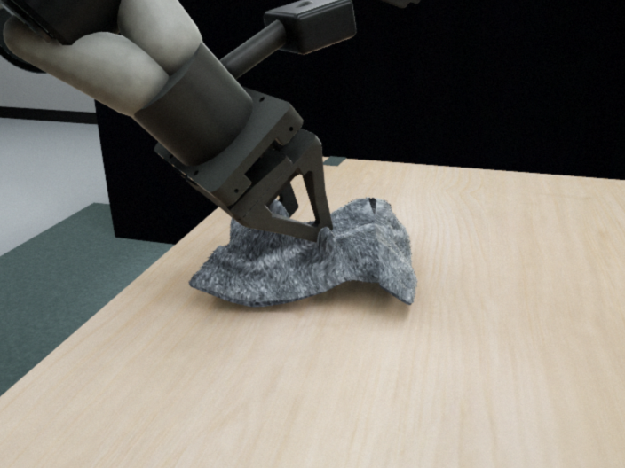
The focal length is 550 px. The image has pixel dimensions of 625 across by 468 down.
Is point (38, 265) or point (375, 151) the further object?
point (38, 265)

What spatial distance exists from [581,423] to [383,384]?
100 mm

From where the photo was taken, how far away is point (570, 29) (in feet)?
4.621

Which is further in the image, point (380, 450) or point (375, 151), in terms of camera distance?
point (375, 151)

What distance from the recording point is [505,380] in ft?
1.000

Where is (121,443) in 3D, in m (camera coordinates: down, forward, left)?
(0.100, 0.263, 0.091)

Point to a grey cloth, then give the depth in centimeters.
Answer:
[253,277], 37.0 centimeters

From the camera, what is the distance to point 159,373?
0.310 metres

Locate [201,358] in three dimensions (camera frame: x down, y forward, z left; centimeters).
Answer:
(7.3, 32.3, 6.5)

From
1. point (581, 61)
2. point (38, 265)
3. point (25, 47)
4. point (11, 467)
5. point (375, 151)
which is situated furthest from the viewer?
point (38, 265)

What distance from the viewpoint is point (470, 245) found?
0.462 m

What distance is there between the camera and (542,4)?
4.698 ft

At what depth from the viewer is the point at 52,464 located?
251 millimetres

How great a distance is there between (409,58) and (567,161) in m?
0.521

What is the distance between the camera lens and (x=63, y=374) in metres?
0.309

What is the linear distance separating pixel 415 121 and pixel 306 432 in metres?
1.444

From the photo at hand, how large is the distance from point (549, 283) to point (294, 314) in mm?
191

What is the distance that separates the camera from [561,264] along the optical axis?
0.432 meters
